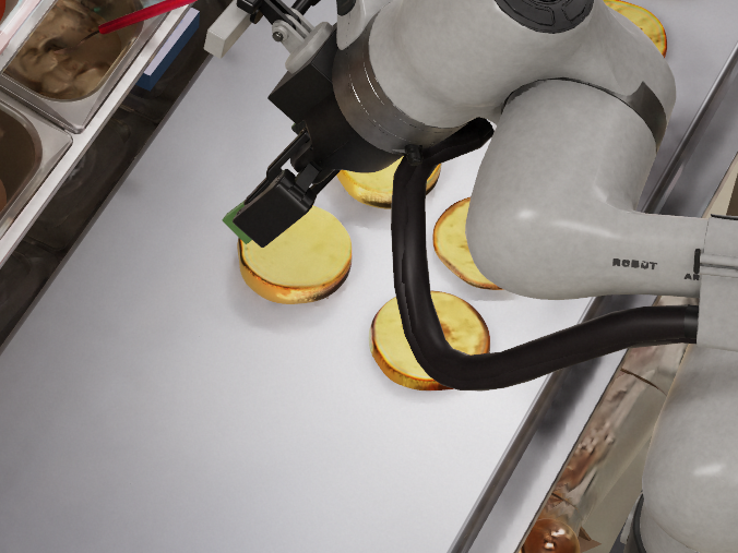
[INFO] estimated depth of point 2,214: 225 cm
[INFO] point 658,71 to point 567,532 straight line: 140 cm
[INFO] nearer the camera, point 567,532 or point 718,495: Point 718,495
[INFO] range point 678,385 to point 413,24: 34 cm
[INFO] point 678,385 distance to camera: 190 cm
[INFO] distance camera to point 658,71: 173 cm
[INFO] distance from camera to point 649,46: 173 cm
